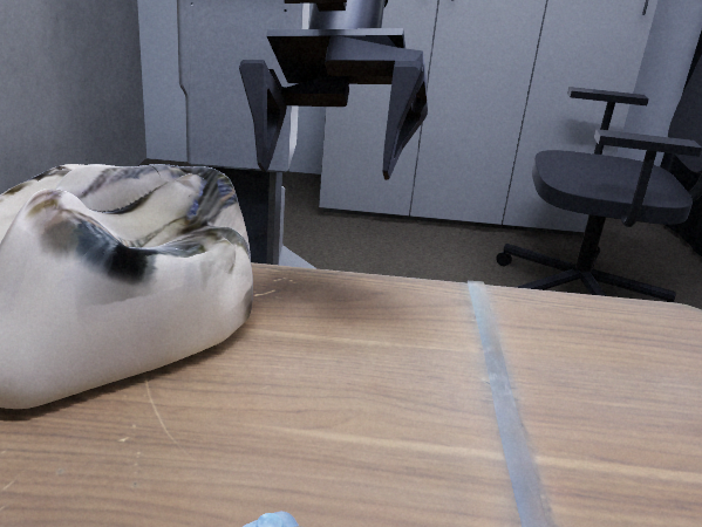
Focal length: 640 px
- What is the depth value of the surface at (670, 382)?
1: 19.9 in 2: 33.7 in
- 1
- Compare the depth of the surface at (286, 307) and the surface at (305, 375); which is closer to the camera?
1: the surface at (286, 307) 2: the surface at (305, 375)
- 2
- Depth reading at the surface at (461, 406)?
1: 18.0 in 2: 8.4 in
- 1
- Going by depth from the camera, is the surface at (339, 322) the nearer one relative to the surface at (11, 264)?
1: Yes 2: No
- 2
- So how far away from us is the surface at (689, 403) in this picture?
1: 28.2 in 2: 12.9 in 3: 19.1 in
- 3
